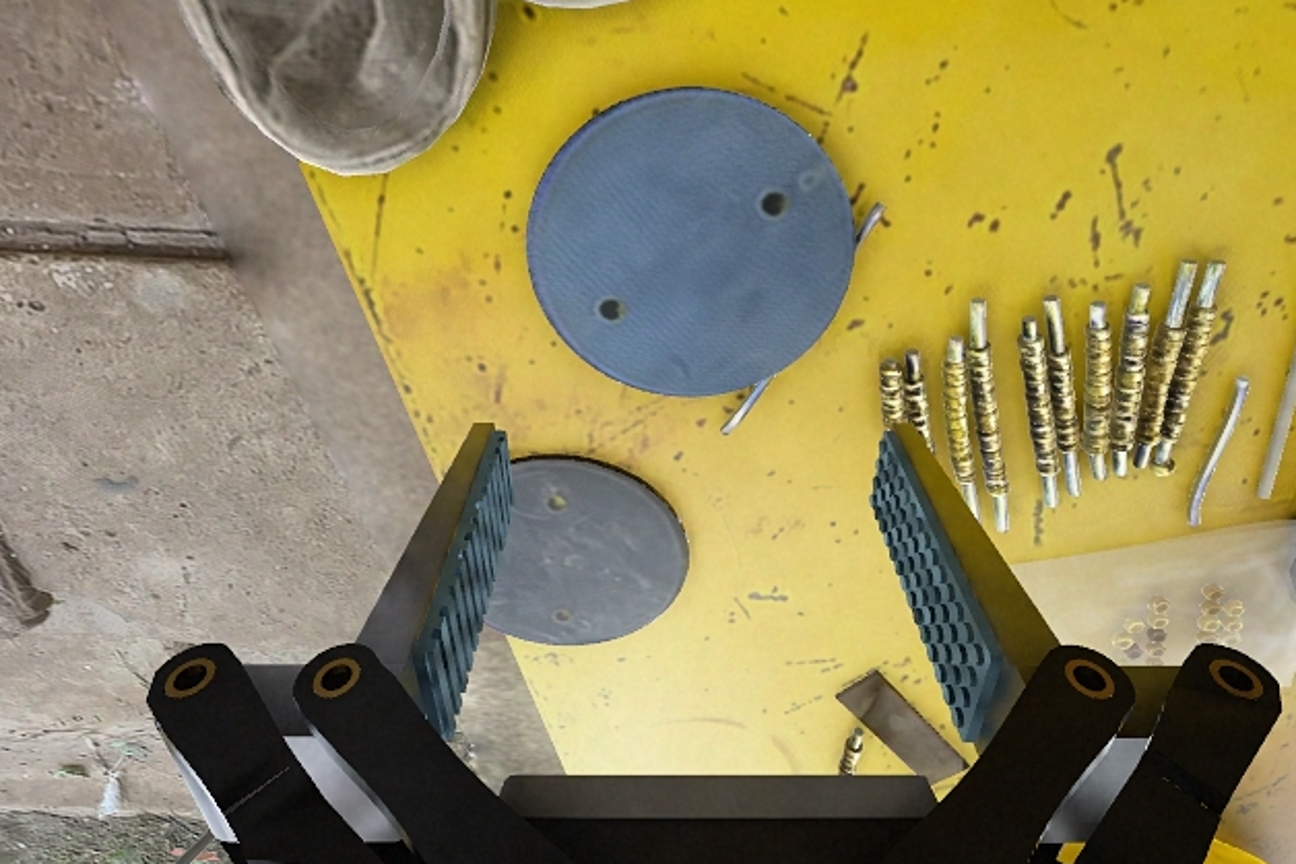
**Question:** In the real world, how wide is the blue-grey disc at x=752, y=264? Give it in inches.
**Answer:** The blue-grey disc at x=752, y=264 is approximately 3.4 inches in width.

**Question:** From the camera's point of view, which is nearer: the blue-grey disc at x=752, y=264 or the light grey rod at x=1276, y=446?
**Answer:** Comparing how far the blue-grey disc at x=752, y=264 and the light grey rod at x=1276, y=446 are from the camera, the nearer is the blue-grey disc.

